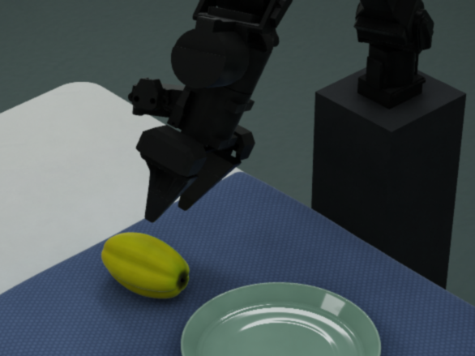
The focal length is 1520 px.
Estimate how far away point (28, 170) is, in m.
1.942
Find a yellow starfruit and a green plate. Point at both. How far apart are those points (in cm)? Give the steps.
Yellow starfruit: pixel (164, 276), depth ≈ 159.2 cm
Green plate: pixel (298, 338), depth ≈ 155.7 cm
Offset across the image ≈ 15.0 cm
Depth offset = 159.2 − 155.7 = 3.5 cm
Total distance = √(offset across the image² + depth offset²) = √(15.0² + 3.5²) = 15.4 cm
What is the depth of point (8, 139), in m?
2.006
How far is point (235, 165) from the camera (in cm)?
162.2
